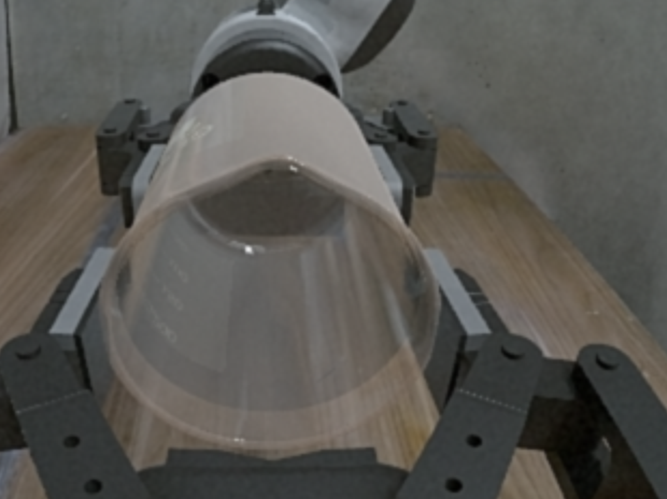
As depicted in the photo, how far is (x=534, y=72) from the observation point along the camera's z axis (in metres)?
0.921

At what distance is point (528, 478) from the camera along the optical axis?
316 mm

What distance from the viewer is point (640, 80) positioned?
93.9cm

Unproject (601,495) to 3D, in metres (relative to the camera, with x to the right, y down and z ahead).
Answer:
(0.047, 0.043, 0.090)

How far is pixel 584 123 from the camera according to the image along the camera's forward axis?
0.968 m

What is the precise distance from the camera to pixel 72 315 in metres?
0.108

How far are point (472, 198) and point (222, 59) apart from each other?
0.473 m

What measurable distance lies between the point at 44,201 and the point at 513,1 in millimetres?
754

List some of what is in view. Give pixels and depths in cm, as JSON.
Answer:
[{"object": "translucent beaker", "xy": [250, 261], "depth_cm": 20.9}]

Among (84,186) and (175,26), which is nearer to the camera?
(84,186)

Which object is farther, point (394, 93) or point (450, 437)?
point (394, 93)

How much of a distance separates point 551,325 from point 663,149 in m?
0.751

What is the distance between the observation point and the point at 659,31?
900 millimetres

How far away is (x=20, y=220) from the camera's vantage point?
56.4cm

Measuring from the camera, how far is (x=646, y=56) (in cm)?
92.0

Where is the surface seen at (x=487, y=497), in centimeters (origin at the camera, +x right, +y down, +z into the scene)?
(2.0, 3.2, 7.0)

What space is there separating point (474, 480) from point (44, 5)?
0.962 meters

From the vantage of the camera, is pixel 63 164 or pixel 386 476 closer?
pixel 386 476
